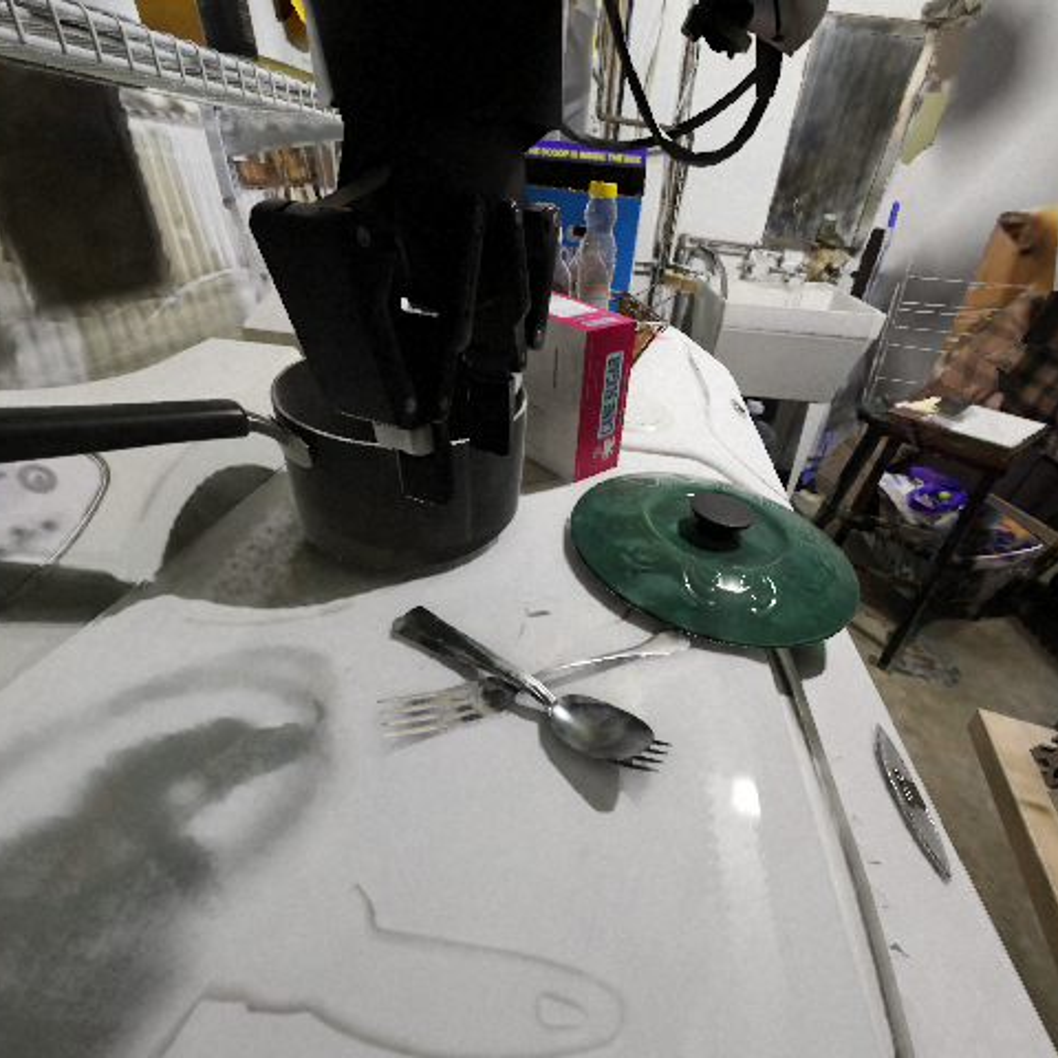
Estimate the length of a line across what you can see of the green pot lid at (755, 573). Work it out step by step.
Actual size ≈ 23.2 cm
Edge pixels: (571, 512), (857, 607)
Size in pixels = √((857 - 571)² + (607 - 512)²) = 301 px
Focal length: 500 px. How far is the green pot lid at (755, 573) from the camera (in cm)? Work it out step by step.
Distance = focal length × actual size / size in pixels = 500 × 23.2 / 301 = 38.5 cm
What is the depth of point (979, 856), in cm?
113.4
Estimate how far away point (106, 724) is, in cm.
25.3
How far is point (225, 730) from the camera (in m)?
0.26
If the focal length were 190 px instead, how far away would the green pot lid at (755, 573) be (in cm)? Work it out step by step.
Distance = focal length × actual size / size in pixels = 190 × 23.2 / 301 = 14.6 cm
